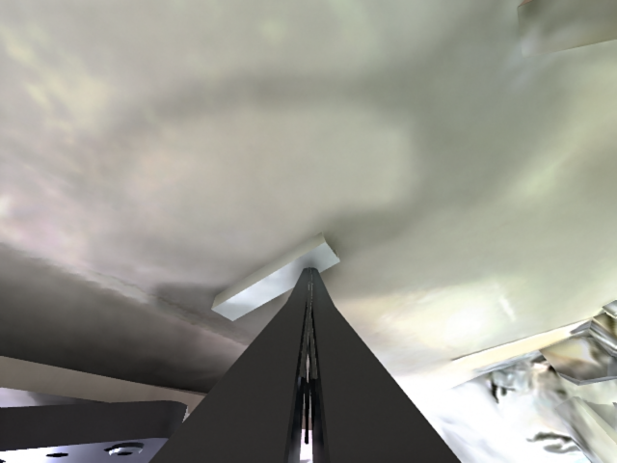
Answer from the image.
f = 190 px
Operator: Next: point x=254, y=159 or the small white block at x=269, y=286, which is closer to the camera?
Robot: Point x=254, y=159.
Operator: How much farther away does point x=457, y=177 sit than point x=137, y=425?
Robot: 24 mm.
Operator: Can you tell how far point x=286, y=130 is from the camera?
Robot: 69 mm.
